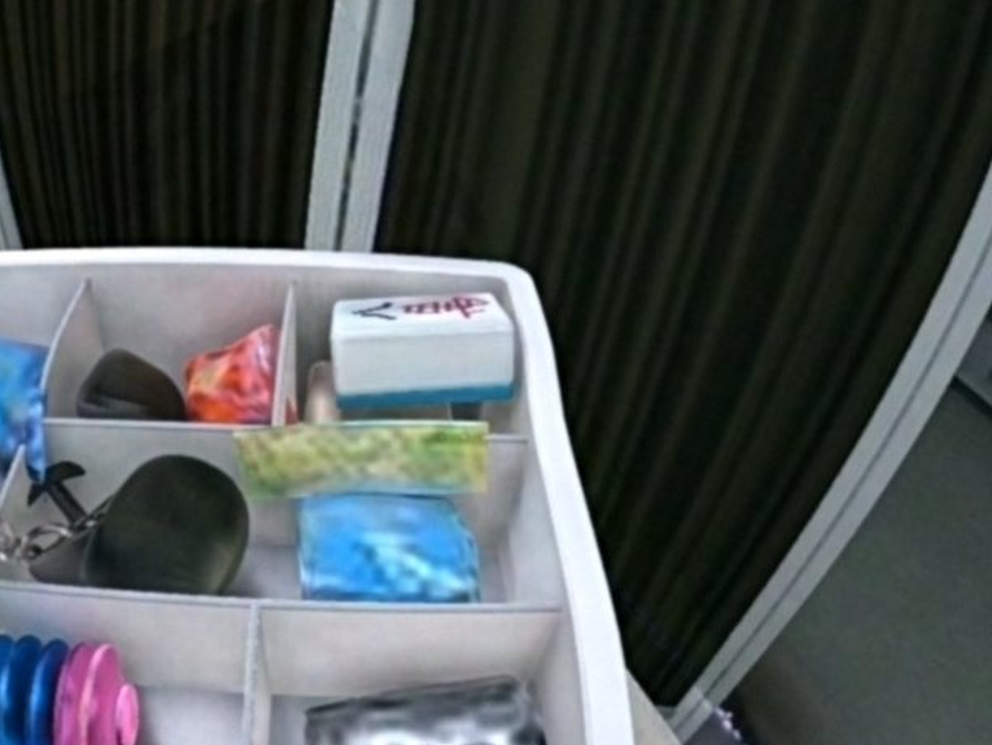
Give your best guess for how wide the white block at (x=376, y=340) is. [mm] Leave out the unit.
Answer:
42
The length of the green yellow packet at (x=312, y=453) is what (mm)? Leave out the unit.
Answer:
55
